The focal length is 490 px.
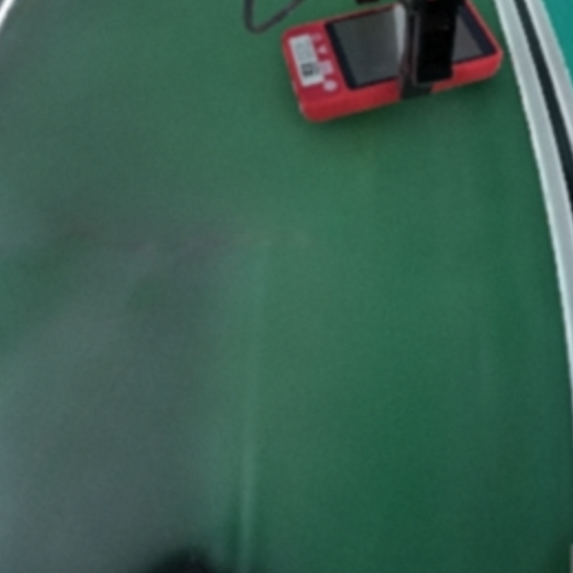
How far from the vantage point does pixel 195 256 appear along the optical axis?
0.253 m

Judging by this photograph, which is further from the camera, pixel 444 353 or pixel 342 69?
pixel 342 69

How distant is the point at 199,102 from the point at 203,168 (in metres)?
0.047

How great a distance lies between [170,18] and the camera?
1.003 feet

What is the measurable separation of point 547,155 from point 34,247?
29.6 cm

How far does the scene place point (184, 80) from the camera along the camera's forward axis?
0.287 meters

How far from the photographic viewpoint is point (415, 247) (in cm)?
23.7

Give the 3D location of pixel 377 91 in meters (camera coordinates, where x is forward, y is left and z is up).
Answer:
(0.241, -0.048, 0.101)

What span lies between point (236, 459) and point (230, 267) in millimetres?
95

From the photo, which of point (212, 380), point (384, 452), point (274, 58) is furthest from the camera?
point (274, 58)

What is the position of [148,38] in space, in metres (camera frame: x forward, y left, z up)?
(0.303, 0.100, 0.166)

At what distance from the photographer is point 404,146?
0.252 metres

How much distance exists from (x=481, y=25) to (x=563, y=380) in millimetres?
201

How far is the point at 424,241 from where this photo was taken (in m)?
0.237

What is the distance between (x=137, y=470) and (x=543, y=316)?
20.6cm

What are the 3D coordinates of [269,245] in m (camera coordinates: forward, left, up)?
(0.249, 0.008, 0.020)

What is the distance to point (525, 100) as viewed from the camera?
0.243 meters

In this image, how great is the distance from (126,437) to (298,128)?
18.9 centimetres

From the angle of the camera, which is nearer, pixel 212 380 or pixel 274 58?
pixel 212 380

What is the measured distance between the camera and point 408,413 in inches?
8.56

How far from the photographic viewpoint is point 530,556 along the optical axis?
0.621ft

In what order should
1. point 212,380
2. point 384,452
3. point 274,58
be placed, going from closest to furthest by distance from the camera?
1. point 384,452
2. point 212,380
3. point 274,58

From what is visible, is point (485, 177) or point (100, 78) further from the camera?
point (100, 78)
